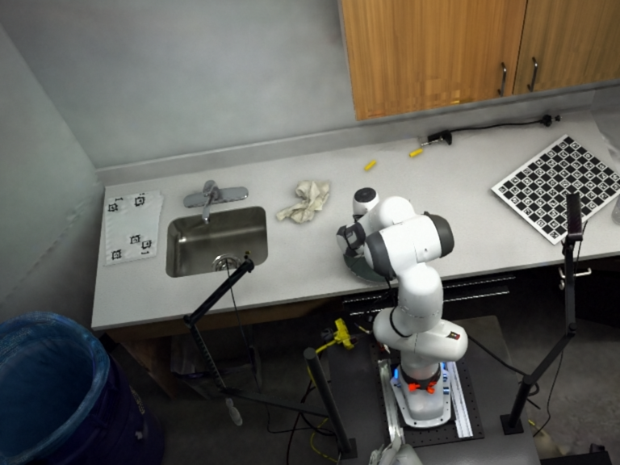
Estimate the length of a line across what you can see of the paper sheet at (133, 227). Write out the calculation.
Real size: about 21.2 cm
Edges: (105, 227), (158, 228)
Apparent size = sqrt((158 - 105)^2 + (228 - 227)^2) = 53 px
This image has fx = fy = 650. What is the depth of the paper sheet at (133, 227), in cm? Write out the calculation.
Distance from the camera = focal length * real size / apparent size = 650 * 21.2 / 53 = 260.0 cm
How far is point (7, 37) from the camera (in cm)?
200.2
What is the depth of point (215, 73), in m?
2.193
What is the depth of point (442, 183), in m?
2.387
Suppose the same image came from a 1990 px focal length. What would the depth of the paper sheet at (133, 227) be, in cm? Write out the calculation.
Distance from the camera = focal length * real size / apparent size = 1990 * 21.2 / 53 = 796.0 cm
